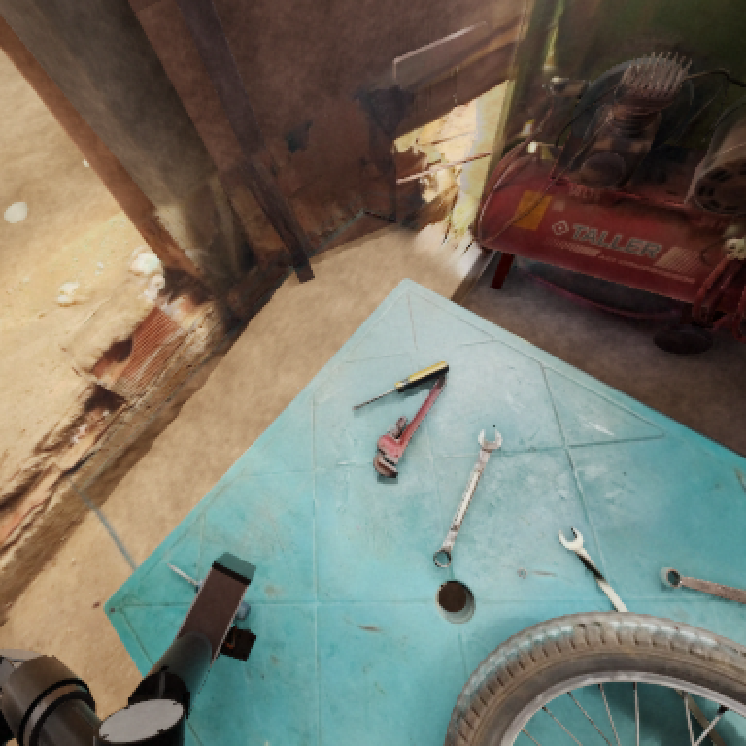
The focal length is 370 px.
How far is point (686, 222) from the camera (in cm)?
93.1
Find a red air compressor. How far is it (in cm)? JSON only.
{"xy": [723, 197], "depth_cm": 82.3}
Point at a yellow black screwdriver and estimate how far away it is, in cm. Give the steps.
Location: (426, 375)
Opposite edges: (351, 408), (448, 365)
Apparent size = √((448 - 351)² + (408 - 365)²) = 106 px
Actual size ≈ 16.9 cm
Depth = focal length × actual size / apparent size = 370 × 16.9 / 106 = 59.0 cm
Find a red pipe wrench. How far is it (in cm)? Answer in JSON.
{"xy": [389, 443], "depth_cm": 55.9}
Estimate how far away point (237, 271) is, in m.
1.356
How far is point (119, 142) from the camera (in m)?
0.884
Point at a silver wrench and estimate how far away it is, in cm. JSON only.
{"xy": [574, 544], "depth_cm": 47.8}
